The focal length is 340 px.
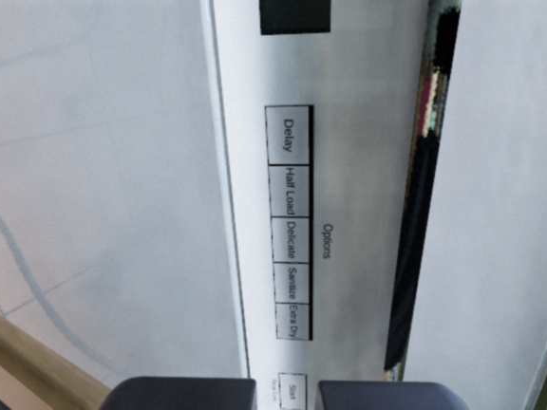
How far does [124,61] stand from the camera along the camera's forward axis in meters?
0.125

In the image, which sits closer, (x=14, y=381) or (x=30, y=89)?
(x=30, y=89)

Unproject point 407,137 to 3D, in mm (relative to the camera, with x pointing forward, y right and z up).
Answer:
(104, 42, 21)

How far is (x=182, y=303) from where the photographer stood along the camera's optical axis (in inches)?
6.49

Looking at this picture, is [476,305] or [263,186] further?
[263,186]

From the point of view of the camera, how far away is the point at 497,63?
67 mm

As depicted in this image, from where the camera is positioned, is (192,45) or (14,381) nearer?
(192,45)

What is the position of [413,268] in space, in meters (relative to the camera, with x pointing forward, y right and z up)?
(0.093, 0.039, -0.018)

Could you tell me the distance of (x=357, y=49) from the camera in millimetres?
100

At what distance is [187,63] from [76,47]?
2.30 inches

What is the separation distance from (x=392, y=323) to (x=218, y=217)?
71 mm

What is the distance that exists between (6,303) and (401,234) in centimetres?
37.1

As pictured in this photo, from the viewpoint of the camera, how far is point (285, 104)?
0.110 meters

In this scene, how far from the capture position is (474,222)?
3.17 inches

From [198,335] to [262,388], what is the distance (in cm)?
4.1

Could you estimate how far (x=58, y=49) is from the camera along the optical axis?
14.2cm

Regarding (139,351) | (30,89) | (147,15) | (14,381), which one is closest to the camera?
(147,15)

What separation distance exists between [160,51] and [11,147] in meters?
0.139

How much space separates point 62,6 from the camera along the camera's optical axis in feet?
0.431

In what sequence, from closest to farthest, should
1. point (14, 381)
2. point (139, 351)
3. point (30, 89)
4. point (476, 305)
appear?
point (476, 305)
point (30, 89)
point (139, 351)
point (14, 381)

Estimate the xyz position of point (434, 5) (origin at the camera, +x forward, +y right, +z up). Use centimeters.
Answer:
(6.8, 3.3, 4.1)

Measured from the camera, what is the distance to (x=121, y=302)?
0.650ft

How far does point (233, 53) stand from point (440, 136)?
6.6 cm
